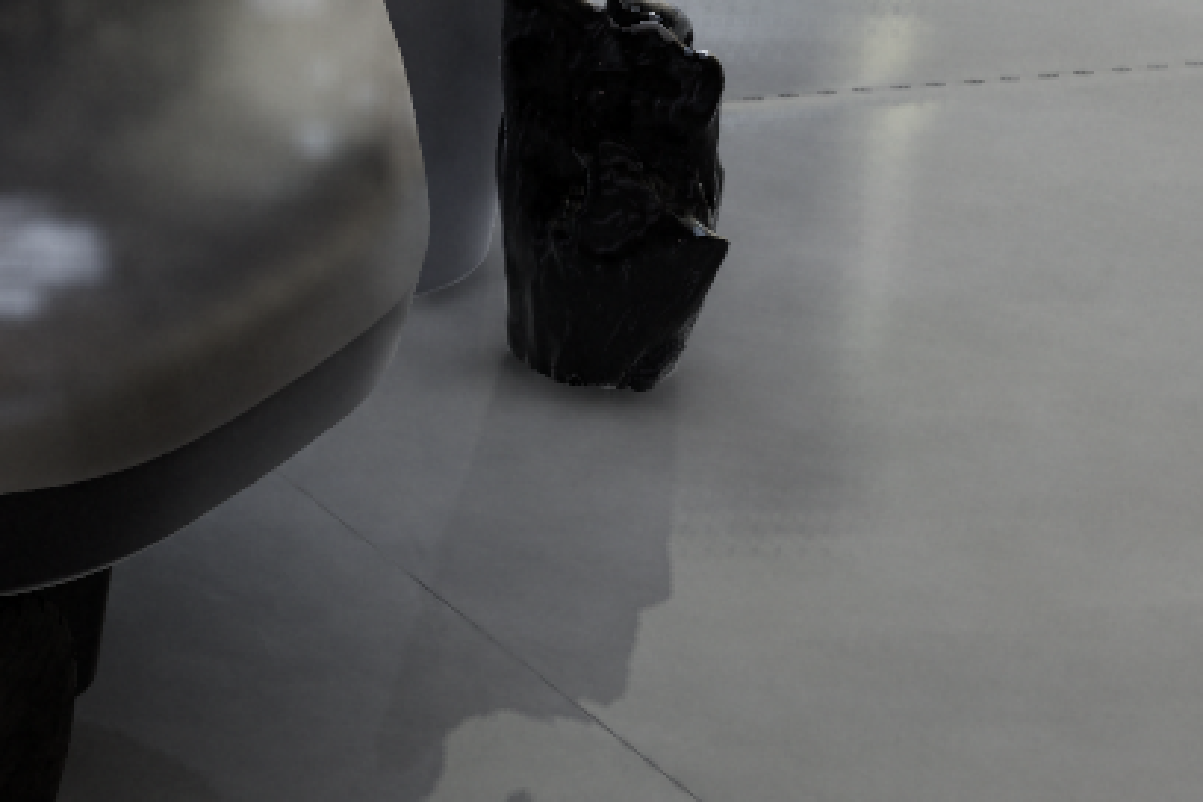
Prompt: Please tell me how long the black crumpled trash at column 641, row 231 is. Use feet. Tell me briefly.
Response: Estimated 0.5 feet.

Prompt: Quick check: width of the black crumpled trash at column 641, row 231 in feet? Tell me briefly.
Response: Just about 0.3 feet.

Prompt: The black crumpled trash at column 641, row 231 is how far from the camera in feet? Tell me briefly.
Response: Close to 10.3 feet.

